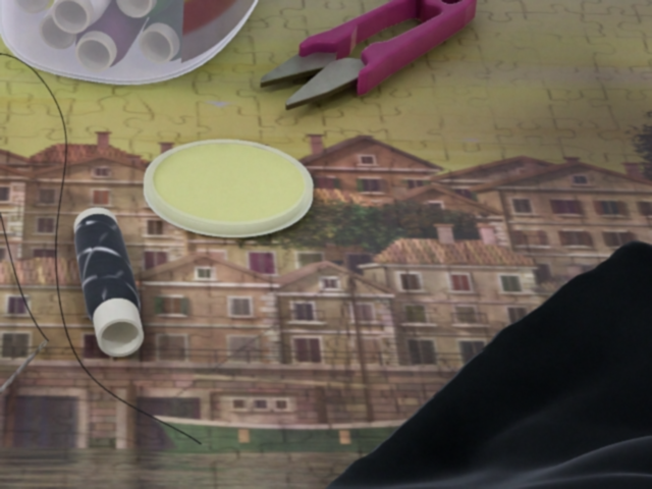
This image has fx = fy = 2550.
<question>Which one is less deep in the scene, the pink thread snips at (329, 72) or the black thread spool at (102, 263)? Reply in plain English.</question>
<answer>Measured from the camera, the closer of the pink thread snips at (329, 72) and the black thread spool at (102, 263) is the black thread spool.</answer>
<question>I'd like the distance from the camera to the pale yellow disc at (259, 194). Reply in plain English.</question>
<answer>The camera depth at the pale yellow disc at (259, 194) is 70.5 cm.</answer>
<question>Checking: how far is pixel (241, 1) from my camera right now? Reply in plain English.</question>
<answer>The range from the camera to pixel (241, 1) is 77.8 cm.</answer>
